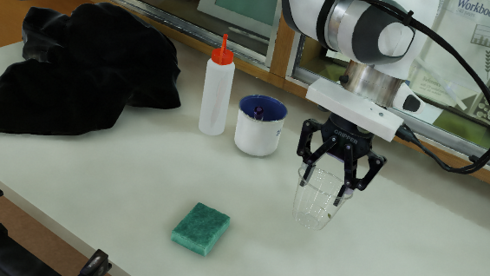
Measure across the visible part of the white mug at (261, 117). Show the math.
Real span ≈ 12.3 cm
Edge pixels: (257, 155), (264, 95)
Span in the image = √((264 − 257)² + (155 − 95)²) = 60 px
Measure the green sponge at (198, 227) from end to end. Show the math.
Real span ≈ 6.3 cm
Edge pixels: (184, 217), (217, 241)
Span in the image = √((217 − 184)² + (241 − 217)²) = 41 px
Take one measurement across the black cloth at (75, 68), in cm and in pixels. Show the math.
Real span ≈ 33.3 cm
Edge pixels: (6, 68), (178, 68)
Span in the image = 178 − 6 = 172 px
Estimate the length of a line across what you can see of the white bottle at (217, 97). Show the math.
Real span ≈ 5.1 cm
Edge pixels: (202, 95), (228, 99)
Span in the image = √((228 − 202)² + (99 − 95)²) = 26 px
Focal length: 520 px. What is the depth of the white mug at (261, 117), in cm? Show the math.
Depth = focal length × real span / span in the image = 520 × 12.3 / 60 = 106.6 cm
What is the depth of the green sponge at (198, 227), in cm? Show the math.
Depth = focal length × real span / span in the image = 520 × 6.3 / 41 = 79.9 cm
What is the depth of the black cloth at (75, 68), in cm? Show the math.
Depth = focal length × real span / span in the image = 520 × 33.3 / 172 = 100.7 cm
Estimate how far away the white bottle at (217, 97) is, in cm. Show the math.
Depth = focal length × real span / span in the image = 520 × 5.1 / 26 = 102.0 cm
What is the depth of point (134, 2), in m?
1.247
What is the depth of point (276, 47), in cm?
107.1
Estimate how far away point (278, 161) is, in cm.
100.8
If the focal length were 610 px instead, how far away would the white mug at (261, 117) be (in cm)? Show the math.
Depth = focal length × real span / span in the image = 610 × 12.3 / 60 = 125.0 cm
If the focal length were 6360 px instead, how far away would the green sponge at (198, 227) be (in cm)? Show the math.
Depth = focal length × real span / span in the image = 6360 × 6.3 / 41 = 977.3 cm
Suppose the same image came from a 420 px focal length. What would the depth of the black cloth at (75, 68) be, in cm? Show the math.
Depth = focal length × real span / span in the image = 420 × 33.3 / 172 = 81.3 cm
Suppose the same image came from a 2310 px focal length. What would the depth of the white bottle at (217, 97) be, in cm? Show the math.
Depth = focal length × real span / span in the image = 2310 × 5.1 / 26 = 453.1 cm
